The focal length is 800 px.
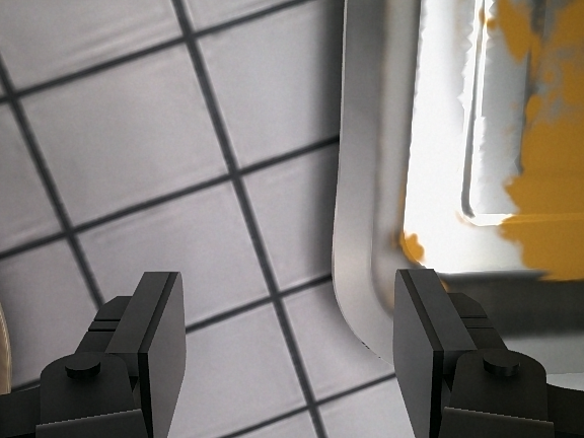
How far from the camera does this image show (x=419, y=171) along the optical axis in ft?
0.734

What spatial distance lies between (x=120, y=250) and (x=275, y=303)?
1.85 inches

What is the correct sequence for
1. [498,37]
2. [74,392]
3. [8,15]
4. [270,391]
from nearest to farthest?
[74,392]
[8,15]
[498,37]
[270,391]

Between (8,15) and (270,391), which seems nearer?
(8,15)

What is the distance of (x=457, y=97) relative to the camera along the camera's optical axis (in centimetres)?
21.9

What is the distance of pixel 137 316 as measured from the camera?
131mm

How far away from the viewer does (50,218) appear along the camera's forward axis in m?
0.209

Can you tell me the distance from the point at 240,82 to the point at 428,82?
0.051 m

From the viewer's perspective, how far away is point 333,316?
0.235 m

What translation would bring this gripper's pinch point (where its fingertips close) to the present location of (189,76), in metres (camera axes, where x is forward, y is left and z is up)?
(0.052, 0.026, 0.058)

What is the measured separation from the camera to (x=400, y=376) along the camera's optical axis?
151mm

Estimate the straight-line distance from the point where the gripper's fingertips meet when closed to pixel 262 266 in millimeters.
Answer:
73

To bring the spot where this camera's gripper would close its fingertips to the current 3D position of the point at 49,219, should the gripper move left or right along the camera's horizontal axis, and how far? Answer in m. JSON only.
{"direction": "left", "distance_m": 0.064}

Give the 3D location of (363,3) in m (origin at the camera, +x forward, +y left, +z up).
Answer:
(0.191, -0.017, 0.051)

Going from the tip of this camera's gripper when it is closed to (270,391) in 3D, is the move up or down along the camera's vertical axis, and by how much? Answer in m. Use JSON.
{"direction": "down", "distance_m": 0.031}

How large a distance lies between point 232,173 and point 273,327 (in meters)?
0.048

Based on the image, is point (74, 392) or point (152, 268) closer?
point (74, 392)

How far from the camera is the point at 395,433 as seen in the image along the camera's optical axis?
0.824 feet

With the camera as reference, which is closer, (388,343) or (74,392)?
(74,392)

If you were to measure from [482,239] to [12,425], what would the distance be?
0.159 m

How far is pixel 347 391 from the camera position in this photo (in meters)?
0.243

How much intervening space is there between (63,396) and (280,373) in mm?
136

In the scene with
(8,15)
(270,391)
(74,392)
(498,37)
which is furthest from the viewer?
(270,391)

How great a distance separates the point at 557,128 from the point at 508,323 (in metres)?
0.057

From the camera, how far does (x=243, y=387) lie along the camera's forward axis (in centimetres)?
23.5

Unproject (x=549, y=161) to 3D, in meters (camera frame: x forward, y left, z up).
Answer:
(0.231, -0.073, 0.016)

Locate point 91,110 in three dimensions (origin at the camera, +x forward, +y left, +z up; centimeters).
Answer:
(20.3, 5.2, 2.8)
